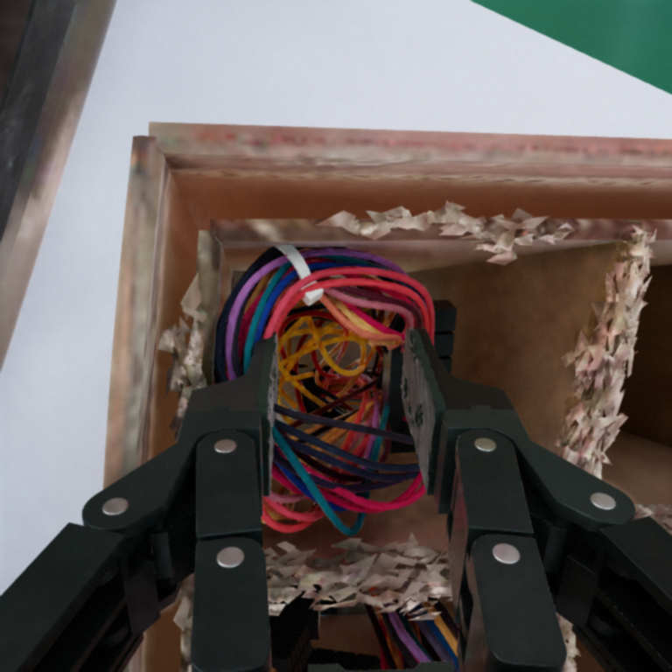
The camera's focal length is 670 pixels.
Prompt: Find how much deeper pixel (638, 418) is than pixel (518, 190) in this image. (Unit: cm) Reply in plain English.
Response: 11.5 centimeters farther.

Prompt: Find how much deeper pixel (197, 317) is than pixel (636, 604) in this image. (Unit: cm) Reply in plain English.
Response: 4.2 centimeters farther.

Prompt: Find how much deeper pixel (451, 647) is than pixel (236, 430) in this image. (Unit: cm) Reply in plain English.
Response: 3.8 centimeters farther.

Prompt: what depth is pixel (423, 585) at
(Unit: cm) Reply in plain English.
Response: Estimated at 15.5 centimeters.

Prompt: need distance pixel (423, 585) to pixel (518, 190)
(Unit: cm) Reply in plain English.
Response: Looks like 10.5 centimeters.

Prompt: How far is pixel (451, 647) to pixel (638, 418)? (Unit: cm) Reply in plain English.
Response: Estimated: 17.5 centimeters.

